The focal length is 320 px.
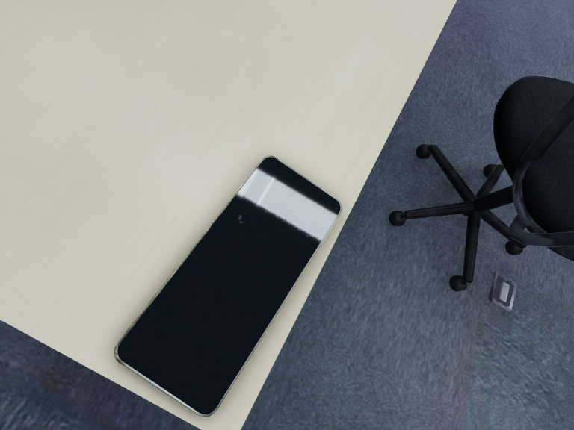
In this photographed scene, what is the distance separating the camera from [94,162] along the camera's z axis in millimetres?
214

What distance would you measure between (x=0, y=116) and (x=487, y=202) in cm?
113.0

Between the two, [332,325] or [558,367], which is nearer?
[332,325]

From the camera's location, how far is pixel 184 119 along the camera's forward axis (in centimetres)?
23.7

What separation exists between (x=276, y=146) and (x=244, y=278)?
0.341ft

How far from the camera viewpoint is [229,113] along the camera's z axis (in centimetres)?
24.7

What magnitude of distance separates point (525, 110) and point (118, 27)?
810 millimetres

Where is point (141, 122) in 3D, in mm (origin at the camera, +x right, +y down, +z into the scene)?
(-103, -66, 228)

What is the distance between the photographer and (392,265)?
3.483 feet

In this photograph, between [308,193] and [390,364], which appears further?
[390,364]

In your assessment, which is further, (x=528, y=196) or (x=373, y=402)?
(x=373, y=402)

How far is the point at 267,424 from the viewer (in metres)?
0.853

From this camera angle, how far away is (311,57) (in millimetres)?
279

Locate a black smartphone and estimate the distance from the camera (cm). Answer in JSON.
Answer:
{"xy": [222, 298], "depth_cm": 20.1}

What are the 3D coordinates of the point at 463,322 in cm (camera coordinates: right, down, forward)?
(58.2, 35.5, 107.0)

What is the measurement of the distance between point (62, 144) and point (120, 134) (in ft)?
0.116

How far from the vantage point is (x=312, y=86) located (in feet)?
0.891

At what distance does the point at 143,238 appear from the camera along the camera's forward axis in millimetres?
209
